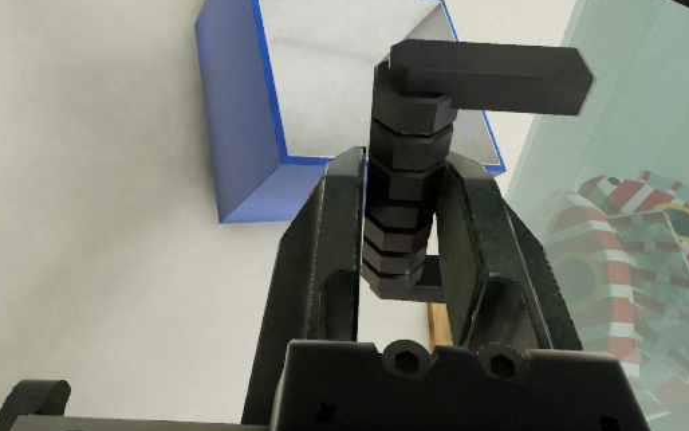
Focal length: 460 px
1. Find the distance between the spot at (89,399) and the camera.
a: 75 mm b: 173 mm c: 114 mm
b
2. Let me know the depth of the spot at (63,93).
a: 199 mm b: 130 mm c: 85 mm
a
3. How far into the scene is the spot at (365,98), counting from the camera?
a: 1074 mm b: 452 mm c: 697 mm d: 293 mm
d
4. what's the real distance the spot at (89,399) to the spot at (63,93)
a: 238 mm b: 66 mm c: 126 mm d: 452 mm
c
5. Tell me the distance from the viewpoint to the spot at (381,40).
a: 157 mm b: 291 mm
b
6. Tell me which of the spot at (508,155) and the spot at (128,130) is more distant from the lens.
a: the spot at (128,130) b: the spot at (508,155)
b
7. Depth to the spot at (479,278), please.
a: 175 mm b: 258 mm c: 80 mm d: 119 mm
c
